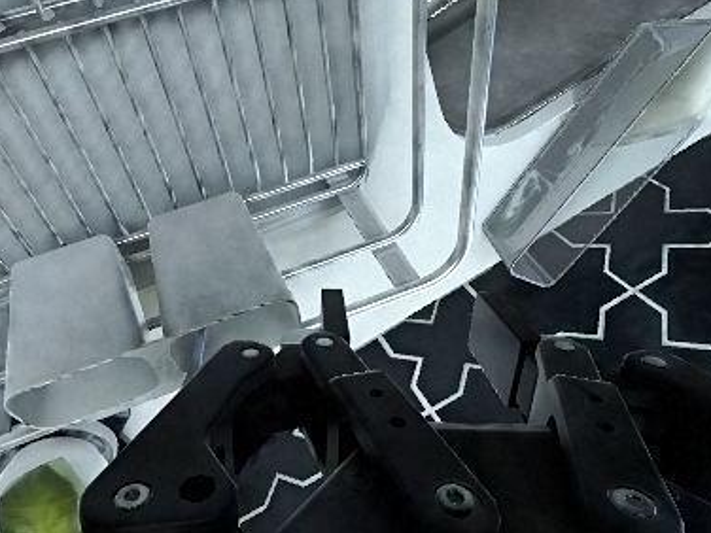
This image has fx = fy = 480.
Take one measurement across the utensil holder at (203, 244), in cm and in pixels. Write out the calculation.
Real size ≈ 14.4 cm
Edge pixels: (7, 358), (277, 268)
Size in the image = √((277 - 7)² + (358 - 268)²) = 285 px
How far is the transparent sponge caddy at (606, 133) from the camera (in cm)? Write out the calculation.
Real size ≈ 8.7 cm
Edge pixels: (573, 108), (655, 172)
Size in the image = √((655 - 573)² + (172 - 108)²) = 104 px
Depth = focal length · real size / size in the image = 480 · 8.7 / 104 = 40.2 cm
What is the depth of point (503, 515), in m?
0.074
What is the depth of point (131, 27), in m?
0.267
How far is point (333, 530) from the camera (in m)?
0.071
